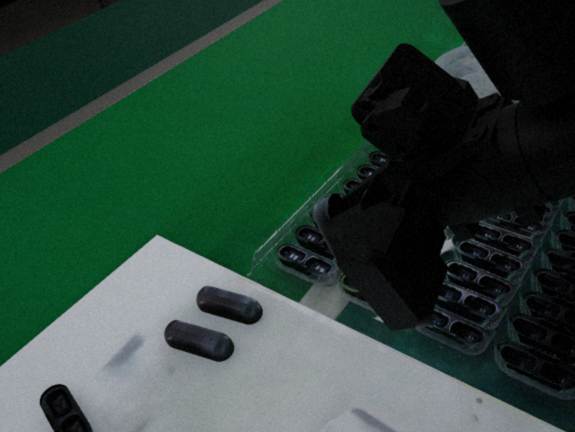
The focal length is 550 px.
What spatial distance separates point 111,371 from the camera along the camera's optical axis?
483mm

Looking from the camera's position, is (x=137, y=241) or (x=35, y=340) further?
(x=137, y=241)

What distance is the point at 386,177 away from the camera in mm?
378

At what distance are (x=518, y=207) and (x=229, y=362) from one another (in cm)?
28.4

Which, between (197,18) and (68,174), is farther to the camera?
(197,18)

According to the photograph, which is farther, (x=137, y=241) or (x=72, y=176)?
(x=72, y=176)

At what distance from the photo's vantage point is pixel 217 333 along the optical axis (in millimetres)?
476

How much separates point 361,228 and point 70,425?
0.984 feet

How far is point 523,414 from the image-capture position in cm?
41.6

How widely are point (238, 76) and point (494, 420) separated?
0.660 meters

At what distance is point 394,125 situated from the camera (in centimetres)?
27.4

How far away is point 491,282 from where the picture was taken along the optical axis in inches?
20.20

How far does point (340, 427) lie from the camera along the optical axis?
0.424 metres

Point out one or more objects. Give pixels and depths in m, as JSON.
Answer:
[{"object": "black housing", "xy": [55, 412], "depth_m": 0.446}]

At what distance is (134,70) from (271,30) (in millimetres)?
264

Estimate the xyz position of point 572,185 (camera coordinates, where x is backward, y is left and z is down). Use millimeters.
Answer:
(-269, -141, -15)

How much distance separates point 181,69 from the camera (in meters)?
0.940

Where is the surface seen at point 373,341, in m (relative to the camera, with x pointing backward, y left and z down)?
(-0.478, -0.074, 0.108)
